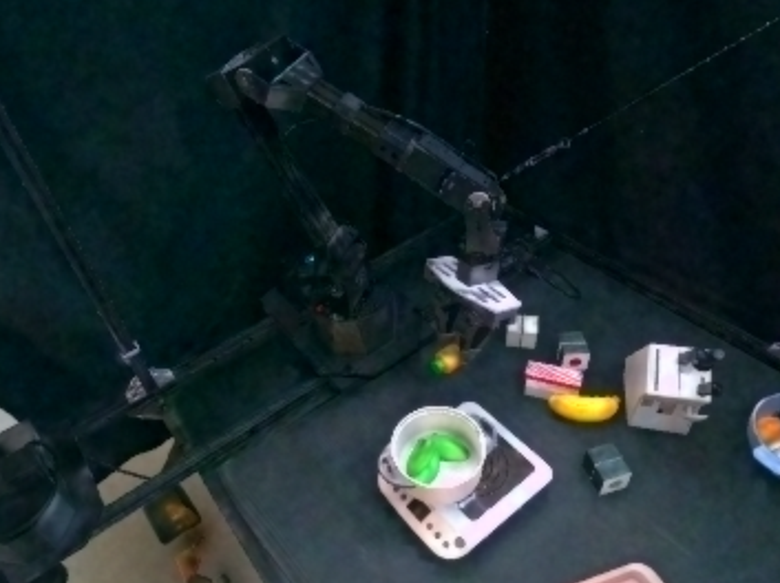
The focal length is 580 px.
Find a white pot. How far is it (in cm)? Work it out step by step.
Location: (405, 433)
Edges: (395, 430), (481, 473)
Apparent size = √((481 − 395)² + (473 − 430)²) = 96 px
Physical size ≈ 11.8 cm
Distance = focal length × physical size ÷ apparent size = 580 × 11.8 ÷ 96 = 71.3 cm
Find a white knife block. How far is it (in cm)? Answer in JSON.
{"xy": [670, 394], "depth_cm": 69.9}
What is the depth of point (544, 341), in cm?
91.7
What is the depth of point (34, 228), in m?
0.71
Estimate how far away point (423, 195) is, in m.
1.07
